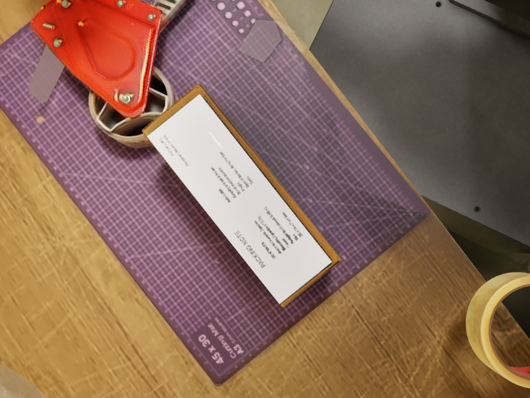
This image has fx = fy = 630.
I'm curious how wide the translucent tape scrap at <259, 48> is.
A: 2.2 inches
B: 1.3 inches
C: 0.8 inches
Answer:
B
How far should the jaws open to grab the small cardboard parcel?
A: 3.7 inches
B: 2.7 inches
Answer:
B
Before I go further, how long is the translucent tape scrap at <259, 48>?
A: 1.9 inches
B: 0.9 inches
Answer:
A
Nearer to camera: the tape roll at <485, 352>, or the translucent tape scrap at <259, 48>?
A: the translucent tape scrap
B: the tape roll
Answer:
B
